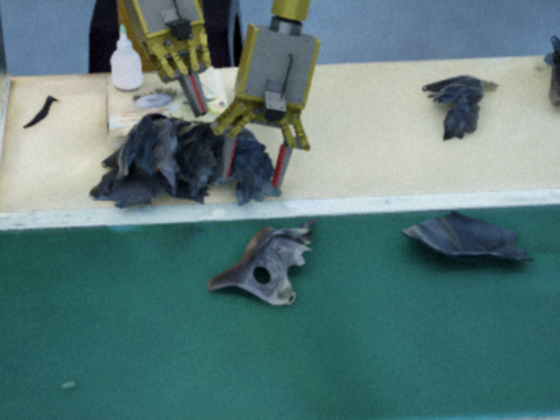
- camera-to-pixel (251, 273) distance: 6.2 feet.
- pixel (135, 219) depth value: 6.5 feet.
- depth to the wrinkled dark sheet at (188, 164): 6.6 feet.
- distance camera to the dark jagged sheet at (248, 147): 6.7 feet.
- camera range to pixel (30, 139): 7.0 feet.
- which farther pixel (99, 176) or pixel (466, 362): Pixel (99, 176).
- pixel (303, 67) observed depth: 6.4 feet.
